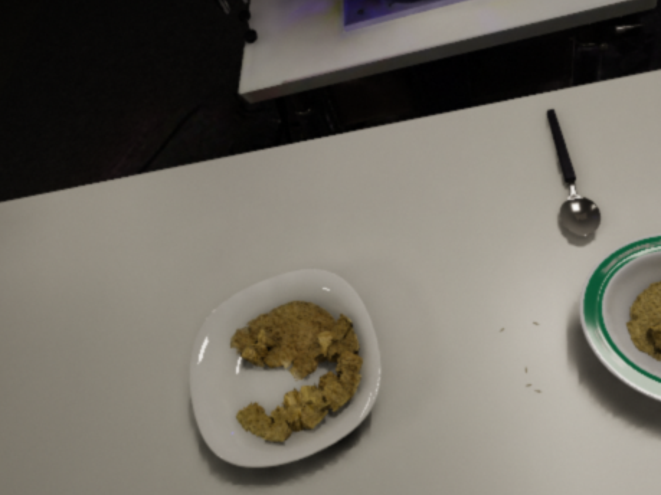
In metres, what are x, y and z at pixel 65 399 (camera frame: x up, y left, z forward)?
(-0.192, 0.336, 0.717)

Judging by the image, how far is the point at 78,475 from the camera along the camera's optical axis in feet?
2.152

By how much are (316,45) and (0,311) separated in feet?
2.048

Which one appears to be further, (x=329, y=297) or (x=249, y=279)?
(x=249, y=279)

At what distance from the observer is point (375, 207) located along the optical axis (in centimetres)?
72.9

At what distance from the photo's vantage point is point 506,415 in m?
0.556

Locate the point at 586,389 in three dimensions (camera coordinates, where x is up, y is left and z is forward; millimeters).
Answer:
(-133, -241, 547)

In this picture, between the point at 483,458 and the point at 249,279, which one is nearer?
the point at 483,458

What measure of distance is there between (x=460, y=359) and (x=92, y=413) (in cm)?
44.4

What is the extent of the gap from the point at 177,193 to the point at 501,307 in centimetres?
49.5

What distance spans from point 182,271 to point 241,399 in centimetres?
21.5

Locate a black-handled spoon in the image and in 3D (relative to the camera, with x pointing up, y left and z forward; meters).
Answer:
[578,209], at (0.042, -0.274, 0.644)

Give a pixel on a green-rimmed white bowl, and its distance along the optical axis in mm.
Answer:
[648,376], 493 mm

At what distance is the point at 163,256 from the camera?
79.3cm

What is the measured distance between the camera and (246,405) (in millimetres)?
634

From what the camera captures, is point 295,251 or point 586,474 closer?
point 586,474

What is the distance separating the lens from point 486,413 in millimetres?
562

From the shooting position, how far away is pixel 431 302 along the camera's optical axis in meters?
0.639

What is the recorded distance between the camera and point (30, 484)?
668 mm
